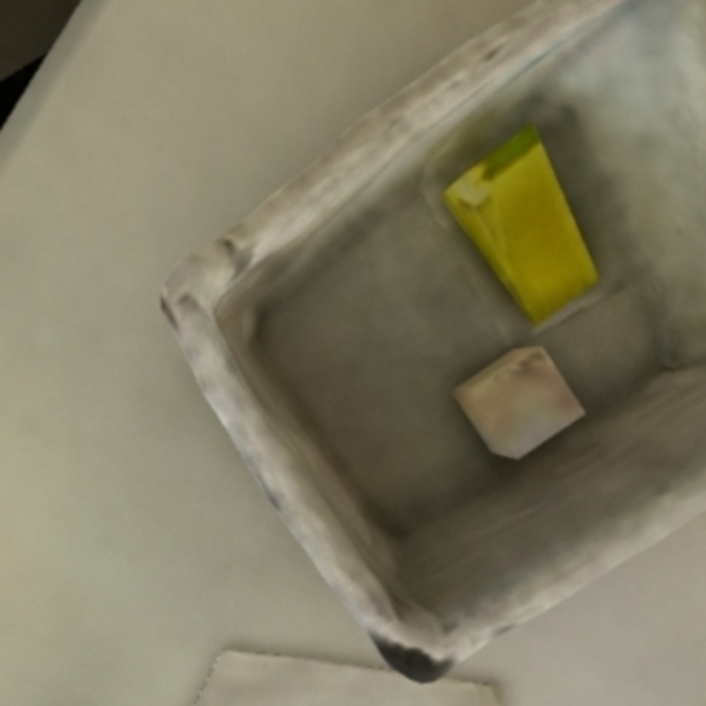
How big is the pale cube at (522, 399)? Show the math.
Real size ≈ 3.6 cm
Edge pixels: (477, 430), (560, 374)
Apparent size = √((560 - 477)² + (430 - 374)²) = 100 px
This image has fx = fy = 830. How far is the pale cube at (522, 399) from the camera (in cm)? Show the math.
Distance from the camera = focal length × real size / apparent size = 830 × 3.6 / 100 = 29.9 cm
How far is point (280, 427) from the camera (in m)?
0.267
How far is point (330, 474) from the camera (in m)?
0.299
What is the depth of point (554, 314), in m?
0.309
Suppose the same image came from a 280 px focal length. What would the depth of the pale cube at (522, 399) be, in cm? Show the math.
Distance from the camera = focal length × real size / apparent size = 280 × 3.6 / 100 = 10.1 cm
